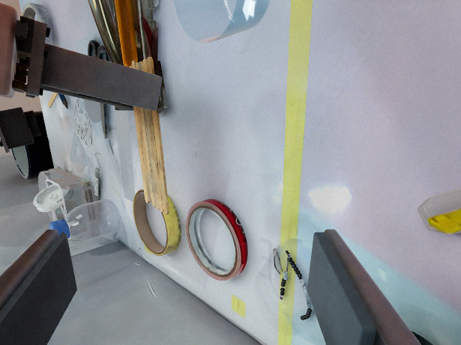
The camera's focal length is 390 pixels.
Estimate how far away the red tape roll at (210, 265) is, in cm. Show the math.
Real size ≈ 8.1 cm
Opposite edges: (201, 201), (232, 277)
Apparent size = √((232 - 201)² + (277 - 201)²) = 82 px
Depth = focal length × real size / apparent size = 390 × 8.1 / 82 = 38.5 cm
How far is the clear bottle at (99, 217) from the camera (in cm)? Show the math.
Real size ≈ 7.3 cm
Opposite edges: (69, 227), (118, 212)
Apparent size = √((118 - 69)² + (227 - 212)²) = 51 px
Depth = focal length × real size / apparent size = 390 × 7.3 / 51 = 55.8 cm
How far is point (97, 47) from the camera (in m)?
0.486
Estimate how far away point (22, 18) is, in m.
0.200
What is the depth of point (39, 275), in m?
0.098
